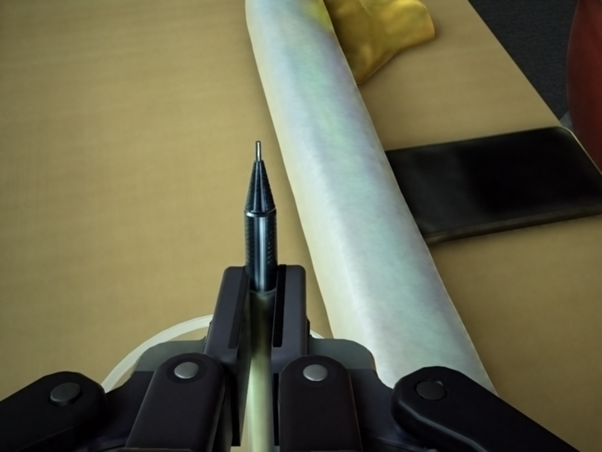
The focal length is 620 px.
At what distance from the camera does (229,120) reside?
1.450 ft

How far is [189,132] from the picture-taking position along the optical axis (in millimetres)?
434

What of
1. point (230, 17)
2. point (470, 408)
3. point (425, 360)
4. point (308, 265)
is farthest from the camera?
point (230, 17)

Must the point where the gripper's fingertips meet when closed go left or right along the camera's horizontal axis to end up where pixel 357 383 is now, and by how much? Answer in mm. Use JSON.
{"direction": "right", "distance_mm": 18}

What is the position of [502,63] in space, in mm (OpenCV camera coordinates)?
(159, -128, 491)

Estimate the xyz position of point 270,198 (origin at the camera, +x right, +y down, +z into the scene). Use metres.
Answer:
(-0.006, -0.006, 0.132)

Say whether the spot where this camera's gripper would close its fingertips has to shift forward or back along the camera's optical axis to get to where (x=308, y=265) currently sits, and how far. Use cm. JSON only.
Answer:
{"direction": "forward", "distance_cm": 21.6}

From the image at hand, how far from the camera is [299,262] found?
0.367m

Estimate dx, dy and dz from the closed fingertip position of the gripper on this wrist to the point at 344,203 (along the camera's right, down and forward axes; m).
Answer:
(0.031, -0.030, 0.173)

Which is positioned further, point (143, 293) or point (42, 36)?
point (42, 36)

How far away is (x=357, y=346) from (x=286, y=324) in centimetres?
1.4

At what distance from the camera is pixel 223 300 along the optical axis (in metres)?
0.129

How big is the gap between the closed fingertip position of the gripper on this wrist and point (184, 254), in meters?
0.227

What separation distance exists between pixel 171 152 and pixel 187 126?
0.026 metres

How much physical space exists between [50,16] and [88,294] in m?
0.284

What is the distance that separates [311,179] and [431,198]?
0.089 meters

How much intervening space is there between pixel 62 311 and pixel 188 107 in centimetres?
17.7

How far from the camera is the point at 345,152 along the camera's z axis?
13.58 inches

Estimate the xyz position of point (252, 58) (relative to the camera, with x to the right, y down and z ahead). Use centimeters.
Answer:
(-3.8, -13.1, 48.7)

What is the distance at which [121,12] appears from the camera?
0.522 meters

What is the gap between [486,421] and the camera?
9.1 cm

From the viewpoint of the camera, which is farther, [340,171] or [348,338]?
[340,171]

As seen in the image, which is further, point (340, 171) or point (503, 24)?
point (503, 24)

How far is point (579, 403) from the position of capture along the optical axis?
0.317 metres

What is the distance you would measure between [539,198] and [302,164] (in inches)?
6.09

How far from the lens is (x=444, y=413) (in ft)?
0.305

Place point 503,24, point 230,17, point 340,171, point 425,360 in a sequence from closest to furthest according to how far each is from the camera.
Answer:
point 425,360, point 340,171, point 230,17, point 503,24
